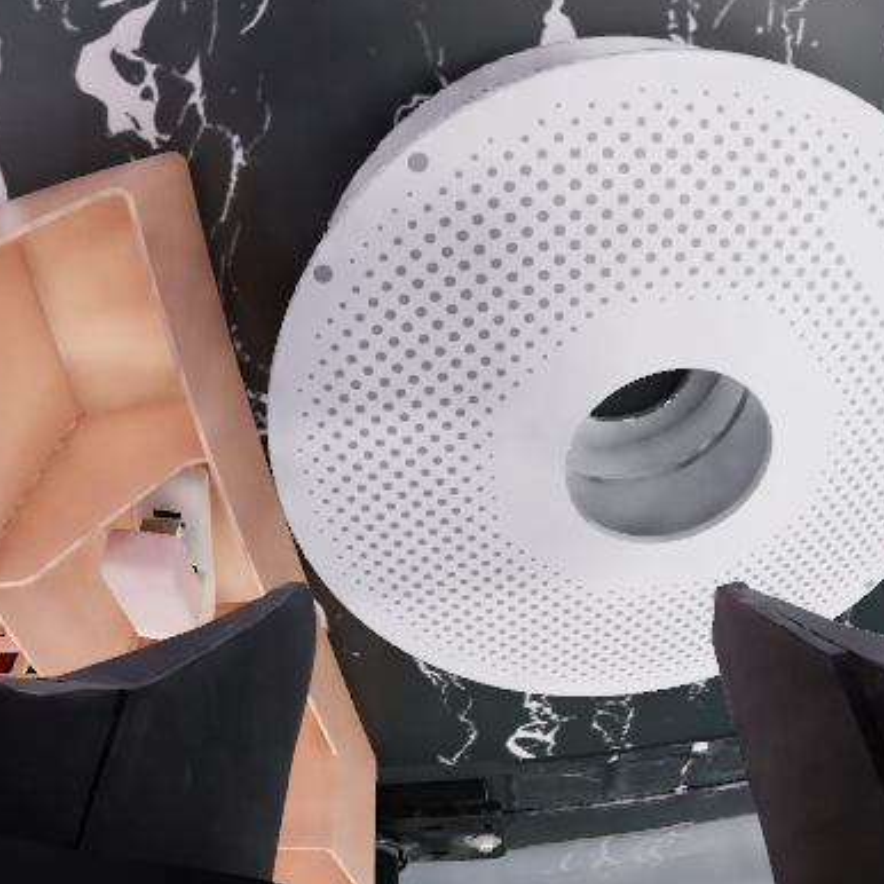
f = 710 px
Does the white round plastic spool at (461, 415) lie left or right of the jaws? Left
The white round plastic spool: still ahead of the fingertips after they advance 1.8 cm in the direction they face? Yes
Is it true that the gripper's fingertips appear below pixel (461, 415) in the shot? Yes
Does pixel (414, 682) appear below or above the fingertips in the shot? Below
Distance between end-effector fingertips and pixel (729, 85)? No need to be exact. 11 cm
